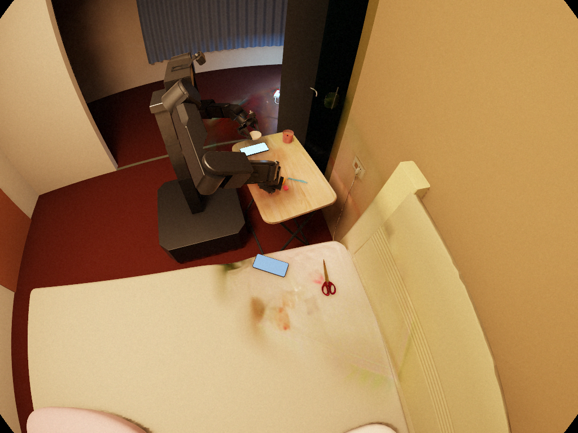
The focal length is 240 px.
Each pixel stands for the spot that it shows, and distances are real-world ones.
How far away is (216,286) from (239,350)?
308 millimetres

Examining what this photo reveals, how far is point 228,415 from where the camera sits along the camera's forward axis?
722mm

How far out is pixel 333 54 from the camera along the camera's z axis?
109.5cm

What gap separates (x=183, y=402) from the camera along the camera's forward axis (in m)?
0.726

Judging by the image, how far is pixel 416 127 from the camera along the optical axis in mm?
764

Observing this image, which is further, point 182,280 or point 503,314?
point 182,280

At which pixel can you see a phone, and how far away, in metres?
(269,264), 1.104 metres

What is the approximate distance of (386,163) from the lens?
39.37 inches

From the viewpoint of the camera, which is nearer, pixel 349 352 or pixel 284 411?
pixel 284 411

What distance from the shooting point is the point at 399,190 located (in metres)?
0.824

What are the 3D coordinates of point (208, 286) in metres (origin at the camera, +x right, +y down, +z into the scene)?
(-0.370, 0.318, 1.029)

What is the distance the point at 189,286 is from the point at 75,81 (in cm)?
195.8

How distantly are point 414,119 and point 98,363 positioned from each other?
1.725 metres

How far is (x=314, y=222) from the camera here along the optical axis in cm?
191.2

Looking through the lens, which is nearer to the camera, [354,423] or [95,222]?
[354,423]

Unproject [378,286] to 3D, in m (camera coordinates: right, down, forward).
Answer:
(0.392, 0.308, 0.978)

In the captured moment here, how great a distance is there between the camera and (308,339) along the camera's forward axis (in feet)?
3.069

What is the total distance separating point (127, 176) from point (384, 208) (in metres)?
2.340
